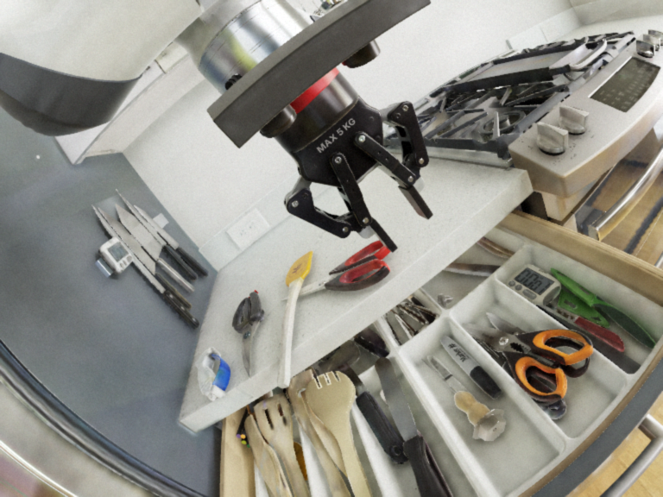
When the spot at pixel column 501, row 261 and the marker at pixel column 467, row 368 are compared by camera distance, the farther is the spot at pixel column 501, row 261.
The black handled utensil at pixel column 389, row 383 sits 403 millimeters from the camera.
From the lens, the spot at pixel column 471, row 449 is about 289 millimeters away.
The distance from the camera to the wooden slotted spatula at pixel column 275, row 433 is 423 millimeters.
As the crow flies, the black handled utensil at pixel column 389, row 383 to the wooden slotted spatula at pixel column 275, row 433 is 199 millimeters.
